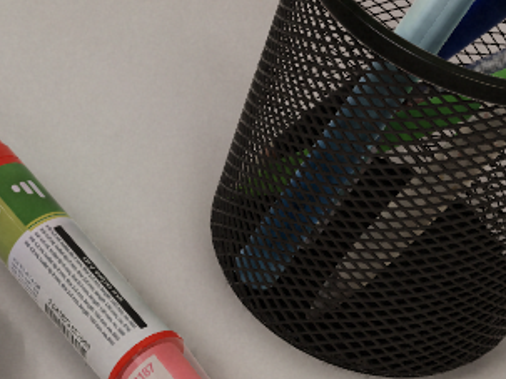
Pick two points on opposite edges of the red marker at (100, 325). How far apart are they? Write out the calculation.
Physical size ≈ 1.9 cm
Endpoints: (75, 347), (138, 295)
Size in the image = √((138 − 75)² + (347 − 295)²) = 82 px
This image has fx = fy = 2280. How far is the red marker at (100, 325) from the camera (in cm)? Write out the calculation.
Depth = focal length × physical size ÷ size in the image = 2280 × 1.9 ÷ 82 = 52.8 cm
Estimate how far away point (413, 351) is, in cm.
57.3
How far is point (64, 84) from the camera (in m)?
0.613
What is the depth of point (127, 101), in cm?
61.5
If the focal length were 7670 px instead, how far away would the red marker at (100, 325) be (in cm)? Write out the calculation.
Depth = focal length × physical size ÷ size in the image = 7670 × 1.9 ÷ 82 = 177.7 cm
